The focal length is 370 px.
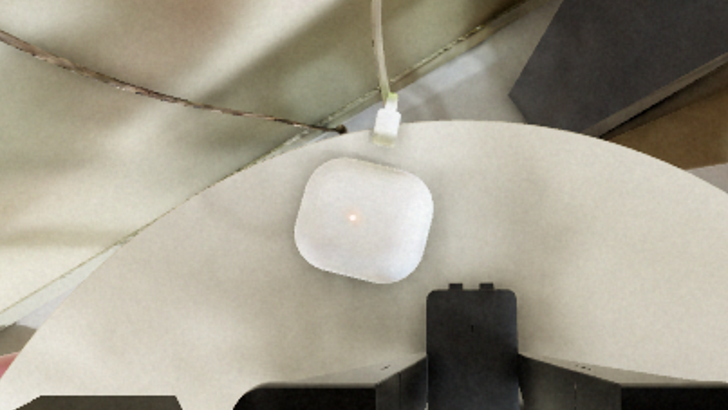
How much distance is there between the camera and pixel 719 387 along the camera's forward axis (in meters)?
0.06

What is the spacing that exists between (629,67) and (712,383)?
1.220 ft

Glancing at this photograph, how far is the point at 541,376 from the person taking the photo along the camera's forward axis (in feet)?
0.36

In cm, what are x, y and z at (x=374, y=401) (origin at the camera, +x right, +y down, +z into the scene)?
(0.4, 3.8, 8.0)

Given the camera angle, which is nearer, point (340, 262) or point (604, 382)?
point (604, 382)

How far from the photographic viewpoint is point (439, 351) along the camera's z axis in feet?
0.47

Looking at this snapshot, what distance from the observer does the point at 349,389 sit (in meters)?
0.08

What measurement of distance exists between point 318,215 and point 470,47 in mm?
698

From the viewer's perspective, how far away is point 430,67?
0.71m

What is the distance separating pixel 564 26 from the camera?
1.239ft

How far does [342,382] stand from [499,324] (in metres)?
0.08

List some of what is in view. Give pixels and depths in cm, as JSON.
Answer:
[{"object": "matte black battery cover", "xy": [459, 345], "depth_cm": 14.2}, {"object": "charging cable", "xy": [389, 121], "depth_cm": 16.2}, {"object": "white earbud case", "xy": [392, 230], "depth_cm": 14.6}]

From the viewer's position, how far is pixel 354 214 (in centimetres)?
15.0

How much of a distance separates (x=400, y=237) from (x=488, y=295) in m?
0.04

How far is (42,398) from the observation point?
0.09 metres

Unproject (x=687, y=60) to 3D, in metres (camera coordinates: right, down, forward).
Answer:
(0.275, -0.121, 0.248)
